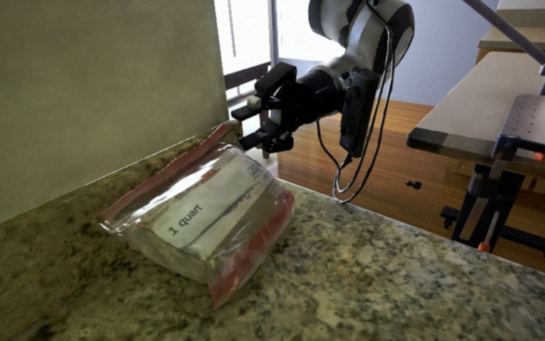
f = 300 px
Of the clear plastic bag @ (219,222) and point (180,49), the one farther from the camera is point (180,49).
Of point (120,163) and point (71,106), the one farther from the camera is point (120,163).
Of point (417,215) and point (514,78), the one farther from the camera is point (417,215).
